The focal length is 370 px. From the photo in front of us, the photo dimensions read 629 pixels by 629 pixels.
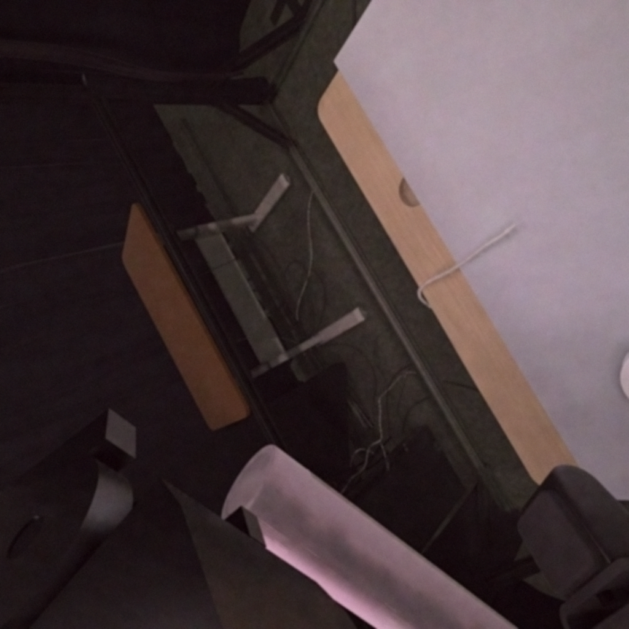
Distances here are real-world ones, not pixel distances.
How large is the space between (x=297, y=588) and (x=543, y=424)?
2.267ft

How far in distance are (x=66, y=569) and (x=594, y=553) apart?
10.6cm

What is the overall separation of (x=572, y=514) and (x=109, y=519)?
0.106m

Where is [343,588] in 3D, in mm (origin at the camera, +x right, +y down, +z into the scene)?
(8, 76, 103)

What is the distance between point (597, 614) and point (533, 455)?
2.066 feet

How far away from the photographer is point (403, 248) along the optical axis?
26.28 inches

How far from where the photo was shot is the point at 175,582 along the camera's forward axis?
19 mm

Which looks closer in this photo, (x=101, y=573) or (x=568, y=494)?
(x=101, y=573)

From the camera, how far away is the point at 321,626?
0.026 metres

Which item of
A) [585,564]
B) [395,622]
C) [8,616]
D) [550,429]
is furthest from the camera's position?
[550,429]

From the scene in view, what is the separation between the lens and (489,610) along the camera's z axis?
0.125 metres

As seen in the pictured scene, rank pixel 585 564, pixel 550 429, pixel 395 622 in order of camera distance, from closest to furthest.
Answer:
1. pixel 585 564
2. pixel 395 622
3. pixel 550 429

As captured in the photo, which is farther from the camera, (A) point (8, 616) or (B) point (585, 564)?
(B) point (585, 564)

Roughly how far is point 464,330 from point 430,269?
0.118 metres

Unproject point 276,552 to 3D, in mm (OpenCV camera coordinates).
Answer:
(-10, 64, 100)

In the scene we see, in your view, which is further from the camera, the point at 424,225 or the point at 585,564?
the point at 424,225

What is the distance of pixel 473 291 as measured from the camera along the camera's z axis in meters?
0.600

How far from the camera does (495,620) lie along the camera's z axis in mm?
122

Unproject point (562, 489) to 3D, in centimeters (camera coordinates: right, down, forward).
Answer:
(6.3, 4.5, 9.5)

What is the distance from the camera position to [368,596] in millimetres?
104

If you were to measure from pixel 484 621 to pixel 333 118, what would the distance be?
0.723 m

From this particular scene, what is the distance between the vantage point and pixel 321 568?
10.1 centimetres

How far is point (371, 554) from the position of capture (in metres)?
0.106
